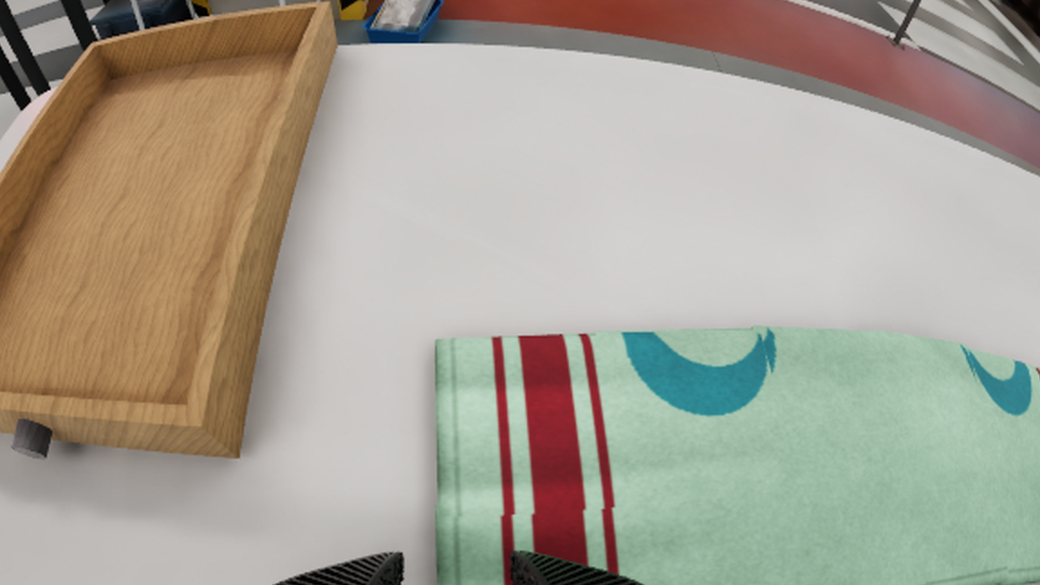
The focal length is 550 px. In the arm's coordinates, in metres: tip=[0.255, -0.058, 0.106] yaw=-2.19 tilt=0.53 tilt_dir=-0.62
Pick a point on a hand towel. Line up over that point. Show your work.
Hand towel: pixel (901, 506)
Where the gripper would land: (456, 569)
Offset right in the picture: about 0.207 m
Offset up in the picture: about 0.005 m
Picture right, in the arm's axes = (cos(yaw), sin(yaw)) = (cos(-2.19), sin(-2.19)) = (-0.580, -0.814)
Picture up, in the arm's axes = (-sin(yaw), cos(yaw)) = (0.814, -0.580)
Move = offset right * picture right + offset up * picture up = 0.207 * (-0.580, -0.814) + 0.005 * (0.814, -0.580) = (-0.116, -0.171) m
Target = tip + move = (0.255, -0.058) + (-0.116, -0.171) = (0.139, -0.229) m
Length of the move = sqrt((-0.116)^2 + (-0.171)^2) = 0.207 m
Lined up to begin with (within 0.02 m)? 0.207 >= 0.02, so no
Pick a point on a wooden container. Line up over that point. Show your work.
Wooden container: pixel (165, 262)
Where the gripper would land: (456, 569)
Offset right in the picture: about -0.150 m
Offset up in the picture: about 0.141 m
Picture right, in the arm's axes = (cos(yaw), sin(yaw)) = (cos(-2.19), sin(-2.19)) = (-0.580, -0.814)
Picture up, in the arm's axes = (-sin(yaw), cos(yaw)) = (0.814, -0.580)
Move = offset right * picture right + offset up * picture up = -0.150 * (-0.580, -0.814) + 0.141 * (0.814, -0.580) = (0.202, 0.040) m
Target = tip + move = (0.255, -0.058) + (0.202, 0.040) = (0.457, -0.018) m
Length of the move = sqrt(0.202^2 + 0.040^2) = 0.206 m
Lined up to begin with (within 0.02 m)? 0.206 >= 0.02, so no
